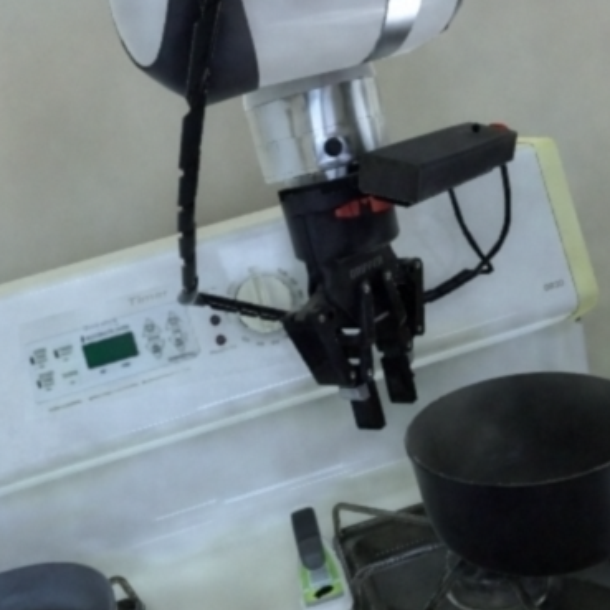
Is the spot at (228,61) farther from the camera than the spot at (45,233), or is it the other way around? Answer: the spot at (45,233)
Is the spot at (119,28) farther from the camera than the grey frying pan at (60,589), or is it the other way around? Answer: the grey frying pan at (60,589)
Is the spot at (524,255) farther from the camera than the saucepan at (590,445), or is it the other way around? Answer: the spot at (524,255)
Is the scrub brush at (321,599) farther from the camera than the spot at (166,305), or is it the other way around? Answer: the spot at (166,305)
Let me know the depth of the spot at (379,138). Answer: 17.6 in
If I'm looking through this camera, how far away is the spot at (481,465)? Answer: 22.9 in
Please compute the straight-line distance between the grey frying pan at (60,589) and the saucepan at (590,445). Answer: 17.0 in
